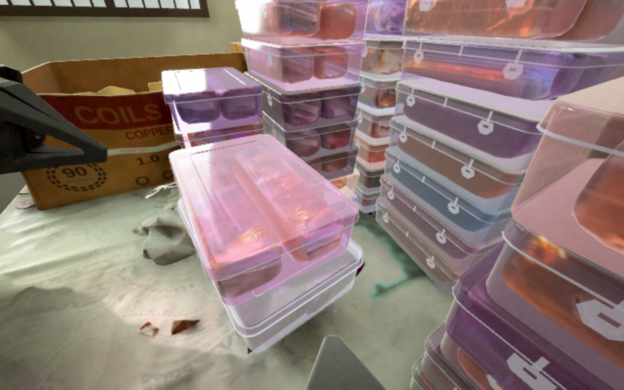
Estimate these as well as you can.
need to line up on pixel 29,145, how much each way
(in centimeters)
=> 25.4 to the left, 7.0 up
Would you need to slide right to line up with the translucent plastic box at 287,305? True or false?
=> False
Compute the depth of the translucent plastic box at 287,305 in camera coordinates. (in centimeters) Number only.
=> 15.1
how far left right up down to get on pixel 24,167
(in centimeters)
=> 24.7 to the left, 5.1 up
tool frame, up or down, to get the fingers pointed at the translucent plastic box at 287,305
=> down
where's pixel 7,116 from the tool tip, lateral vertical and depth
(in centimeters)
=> 23.2 to the left, 8.9 up, 12.7 forward
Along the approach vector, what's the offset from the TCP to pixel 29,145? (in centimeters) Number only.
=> 15.8
